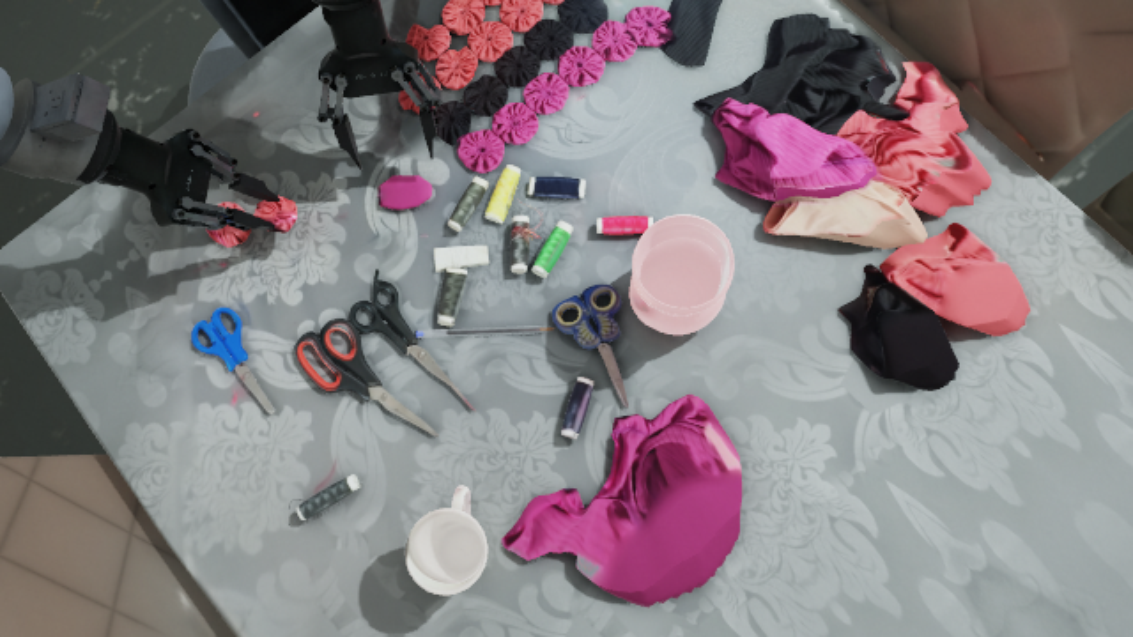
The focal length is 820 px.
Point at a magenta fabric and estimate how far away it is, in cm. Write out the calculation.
Position in the image: (751, 144)
Endpoints: (724, 141), (866, 183)
Apparent span = sqrt((866 - 724)^2 + (183 - 141)^2) = 148 px
Physical span ≈ 14.8 cm
Distance from the camera = focal length * physical span / apparent span = 820 * 14.8 / 148 = 82.0 cm
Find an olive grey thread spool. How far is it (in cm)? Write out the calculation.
Position in the image: (468, 197)
Endpoints: (453, 227), (483, 179)
Apparent span = sqrt((483 - 453)^2 + (227 - 179)^2) = 57 px
Physical span ≈ 6.0 cm
Distance from the camera = focal length * physical span / apparent span = 820 * 6.0 / 57 = 86.3 cm
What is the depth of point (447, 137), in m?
0.892
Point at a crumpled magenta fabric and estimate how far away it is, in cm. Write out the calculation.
Position in the image: (691, 501)
Endpoints: (585, 574), (727, 435)
Apparent span = sqrt((727 - 585)^2 + (574 - 435)^2) = 199 px
Physical span ≈ 18.5 cm
Distance from the camera = focal length * physical span / apparent span = 820 * 18.5 / 199 = 76.2 cm
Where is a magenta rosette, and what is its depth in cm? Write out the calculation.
Position in the image: (404, 193)
Endpoints: (377, 191), (431, 191)
Apparent span = 431 - 377 = 54 px
Physical span ≈ 5.8 cm
Distance from the camera = focal length * physical span / apparent span = 820 * 5.8 / 54 = 88.1 cm
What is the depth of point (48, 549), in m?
0.723
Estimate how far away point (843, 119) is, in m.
0.841
